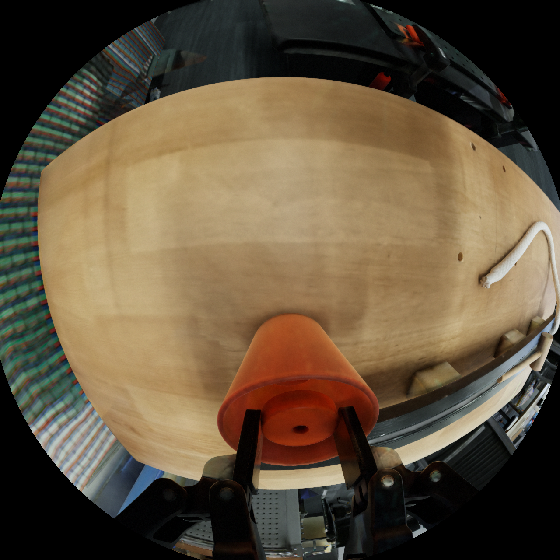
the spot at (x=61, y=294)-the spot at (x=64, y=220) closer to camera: The spot at (x=64, y=220)
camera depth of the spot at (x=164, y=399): 17.5 centimeters
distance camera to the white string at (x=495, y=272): 13.0 centimeters
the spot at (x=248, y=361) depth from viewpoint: 9.1 centimeters
